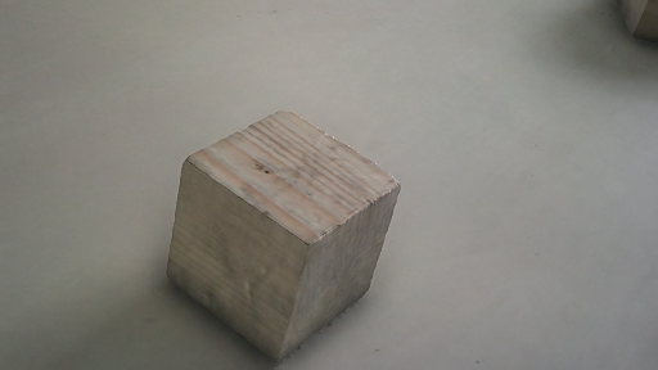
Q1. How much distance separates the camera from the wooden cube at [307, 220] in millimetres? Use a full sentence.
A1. Relative to the camera, the wooden cube at [307, 220] sits at a depth of 284mm.

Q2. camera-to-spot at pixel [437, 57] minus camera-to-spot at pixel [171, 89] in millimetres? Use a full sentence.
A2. The distance from the camera to the spot at pixel [437, 57] exceeds that to the spot at pixel [171, 89] by 70mm.

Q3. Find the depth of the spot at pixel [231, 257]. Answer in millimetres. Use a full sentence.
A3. The range from the camera to the spot at pixel [231, 257] is 298mm.

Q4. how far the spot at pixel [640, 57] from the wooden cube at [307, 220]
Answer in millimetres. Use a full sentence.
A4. distance from the spot at pixel [640, 57] to the wooden cube at [307, 220] is roughly 311mm

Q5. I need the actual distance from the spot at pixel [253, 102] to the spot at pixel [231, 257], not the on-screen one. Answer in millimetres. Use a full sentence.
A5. The spot at pixel [253, 102] and the spot at pixel [231, 257] are 133mm apart.

